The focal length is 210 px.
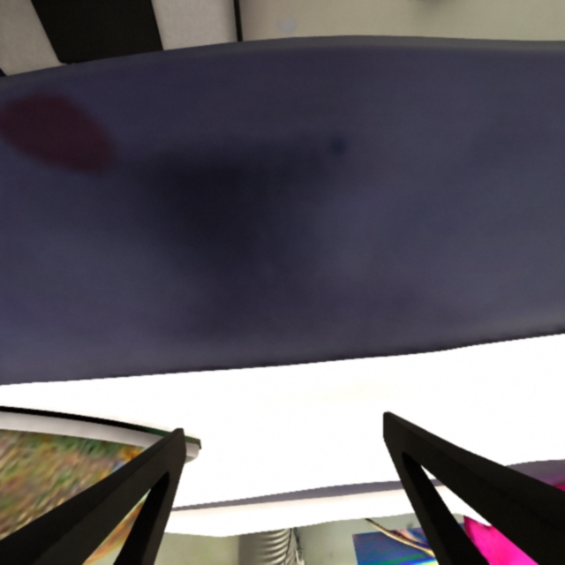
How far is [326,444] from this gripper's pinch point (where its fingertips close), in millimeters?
76

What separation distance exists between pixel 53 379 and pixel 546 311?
0.190m

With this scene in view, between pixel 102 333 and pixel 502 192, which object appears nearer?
pixel 502 192

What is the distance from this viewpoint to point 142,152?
0.041 metres

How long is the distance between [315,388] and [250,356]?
0.125 ft

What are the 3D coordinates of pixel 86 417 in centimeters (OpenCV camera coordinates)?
(-9.7, 6.7, 10.7)

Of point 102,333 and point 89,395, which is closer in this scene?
point 102,333

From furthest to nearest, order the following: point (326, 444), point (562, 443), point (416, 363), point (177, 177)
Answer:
point (562, 443)
point (326, 444)
point (416, 363)
point (177, 177)

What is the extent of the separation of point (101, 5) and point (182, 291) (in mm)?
636

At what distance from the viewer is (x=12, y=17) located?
377 millimetres

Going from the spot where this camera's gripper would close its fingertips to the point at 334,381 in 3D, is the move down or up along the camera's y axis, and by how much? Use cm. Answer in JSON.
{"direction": "up", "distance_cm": 2.3}

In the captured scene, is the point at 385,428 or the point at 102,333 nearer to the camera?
the point at 102,333

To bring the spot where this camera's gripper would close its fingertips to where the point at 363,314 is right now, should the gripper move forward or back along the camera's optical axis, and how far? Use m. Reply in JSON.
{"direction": "back", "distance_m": 0.024}

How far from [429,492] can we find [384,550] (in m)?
0.669

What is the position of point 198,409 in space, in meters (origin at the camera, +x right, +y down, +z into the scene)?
(-0.043, 0.064, 0.108)

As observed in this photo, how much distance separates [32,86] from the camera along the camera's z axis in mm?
40

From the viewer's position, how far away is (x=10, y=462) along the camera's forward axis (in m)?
0.091

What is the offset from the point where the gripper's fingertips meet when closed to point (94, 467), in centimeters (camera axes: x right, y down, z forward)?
(-9.1, 2.1, 0.6)

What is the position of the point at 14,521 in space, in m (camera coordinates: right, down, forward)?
(-0.105, 0.094, 0.085)

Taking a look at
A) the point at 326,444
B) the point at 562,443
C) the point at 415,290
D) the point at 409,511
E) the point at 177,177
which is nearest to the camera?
the point at 177,177

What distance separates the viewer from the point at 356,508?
1.069 feet

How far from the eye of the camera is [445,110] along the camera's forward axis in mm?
41

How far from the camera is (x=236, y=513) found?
0.985 feet

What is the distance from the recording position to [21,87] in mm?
40

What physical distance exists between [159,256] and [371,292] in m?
0.061

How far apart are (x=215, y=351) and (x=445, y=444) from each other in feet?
0.266

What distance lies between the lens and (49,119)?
0.039 meters
